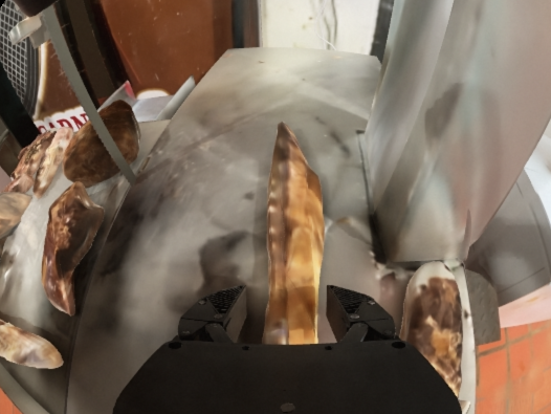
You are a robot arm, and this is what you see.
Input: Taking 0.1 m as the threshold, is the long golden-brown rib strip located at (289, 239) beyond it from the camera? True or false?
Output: True
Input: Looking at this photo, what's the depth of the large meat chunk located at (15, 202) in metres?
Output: 0.26 m
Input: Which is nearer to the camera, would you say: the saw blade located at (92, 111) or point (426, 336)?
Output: Point (426, 336)
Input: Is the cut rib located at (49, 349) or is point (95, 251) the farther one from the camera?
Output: Point (95, 251)
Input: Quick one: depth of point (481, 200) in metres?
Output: 0.14 m
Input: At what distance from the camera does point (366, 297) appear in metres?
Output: 0.14 m
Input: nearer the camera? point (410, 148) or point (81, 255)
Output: Point (410, 148)
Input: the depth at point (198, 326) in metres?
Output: 0.10 m
